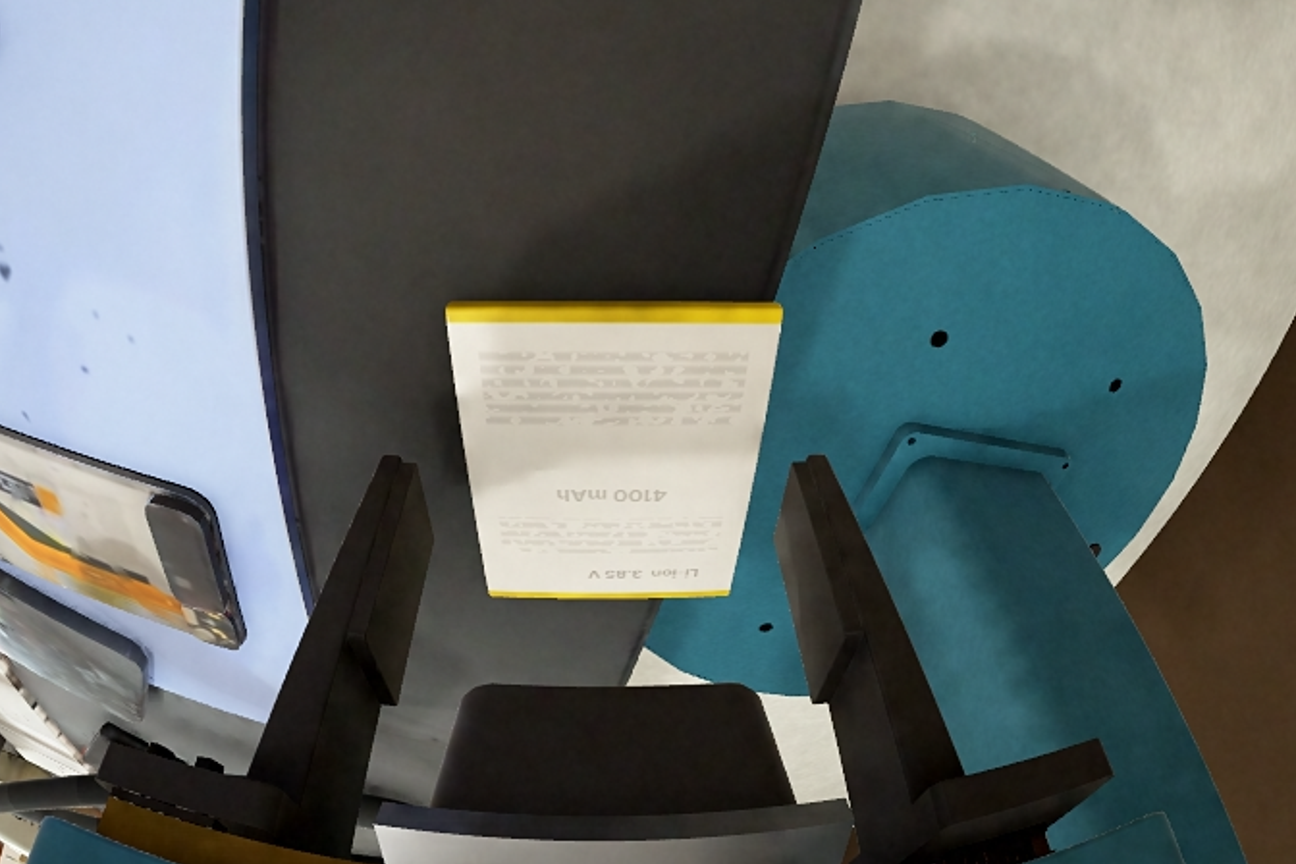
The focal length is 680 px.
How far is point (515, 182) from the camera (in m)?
0.111
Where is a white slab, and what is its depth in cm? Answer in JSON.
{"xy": [26, 716], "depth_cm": 25.5}
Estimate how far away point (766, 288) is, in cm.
12.1
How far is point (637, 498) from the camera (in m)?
0.143
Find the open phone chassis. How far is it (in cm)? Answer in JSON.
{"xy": [132, 562], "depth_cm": 15.5}
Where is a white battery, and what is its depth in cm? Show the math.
Location: (602, 502)
Edges: (464, 449), (759, 449)
Size in the image = 759 - 464 = 295 px
Physical size ≈ 6.1 cm
Distance from the camera = focal length · physical size / size in the image = 680 · 6.1 / 295 = 14.1 cm
